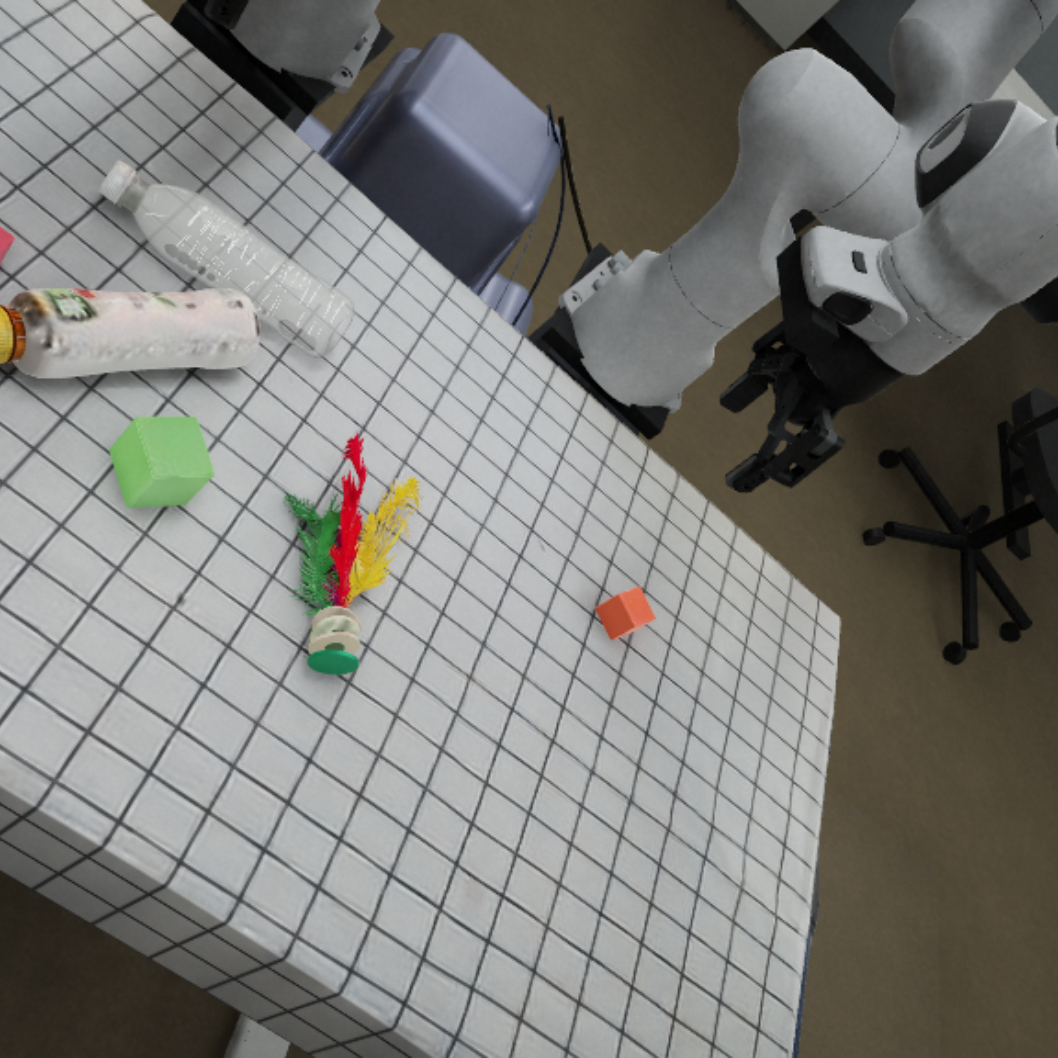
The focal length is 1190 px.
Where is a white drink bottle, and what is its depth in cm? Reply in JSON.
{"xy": [201, 337], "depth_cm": 91.2}
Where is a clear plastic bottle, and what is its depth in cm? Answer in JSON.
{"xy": [278, 298], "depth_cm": 99.4}
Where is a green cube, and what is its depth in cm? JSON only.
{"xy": [146, 458], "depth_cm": 83.6}
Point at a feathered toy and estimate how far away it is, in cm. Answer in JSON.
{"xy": [337, 623], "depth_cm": 89.7}
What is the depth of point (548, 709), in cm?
104.2
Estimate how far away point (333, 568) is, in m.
0.950
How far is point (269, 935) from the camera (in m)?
0.785
